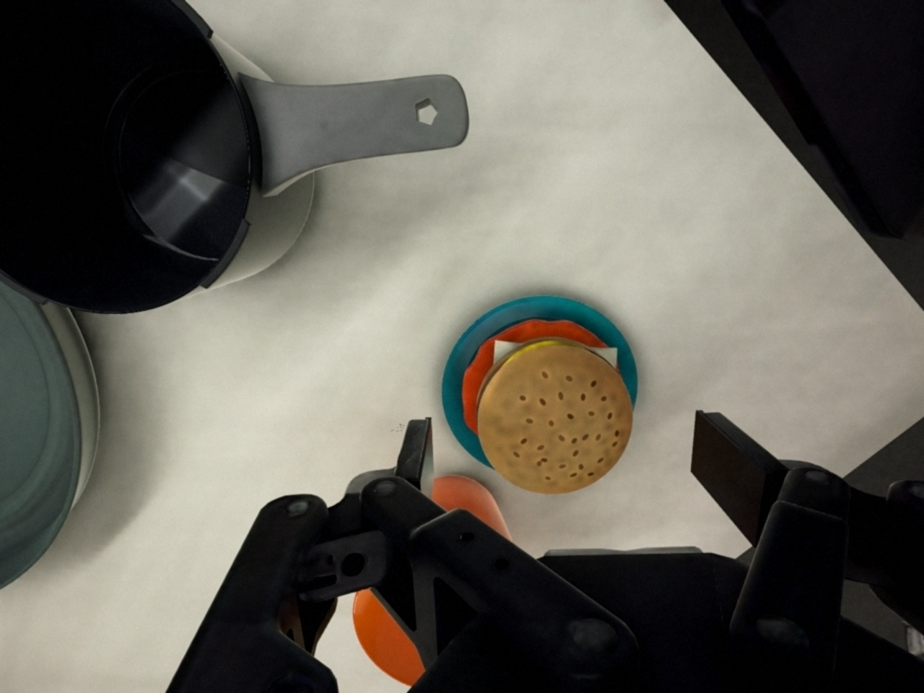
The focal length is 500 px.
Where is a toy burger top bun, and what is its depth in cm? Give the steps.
Pixel: (576, 408)
Endpoints: (477, 420), (633, 420)
Apparent span = 633 − 477 = 156 px
Actual span ≈ 6.4 cm
Distance from the camera = focal length × actual span ÷ apparent span = 500 × 6.4 ÷ 156 = 20.5 cm
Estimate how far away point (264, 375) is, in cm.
27.1
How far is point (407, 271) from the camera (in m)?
0.26
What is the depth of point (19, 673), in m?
0.33
